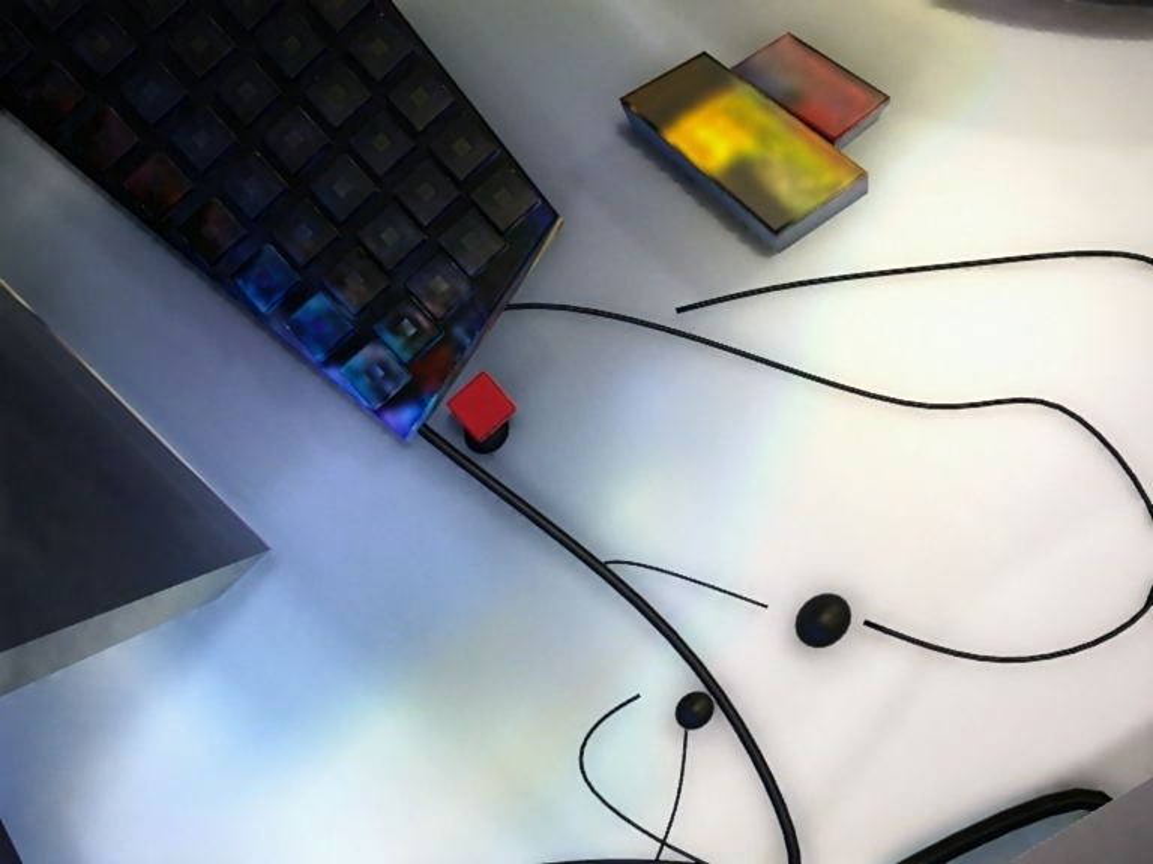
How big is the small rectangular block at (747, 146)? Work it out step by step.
Physical span ≈ 6.0 cm
Edge pixels: (664, 73), (830, 218)
Span in the image = √((830 - 664)² + (218 - 73)²) = 220 px
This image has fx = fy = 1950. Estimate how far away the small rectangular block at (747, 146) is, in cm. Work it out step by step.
Distance from the camera = focal length · physical span / span in the image = 1950 · 6.0 / 220 = 53.2 cm
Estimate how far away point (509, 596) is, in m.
0.548
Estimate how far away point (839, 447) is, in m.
0.541
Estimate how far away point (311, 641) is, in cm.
55.3
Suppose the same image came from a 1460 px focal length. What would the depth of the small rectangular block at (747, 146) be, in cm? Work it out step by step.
Distance from the camera = focal length · physical span / span in the image = 1460 · 6.0 / 220 = 39.8 cm
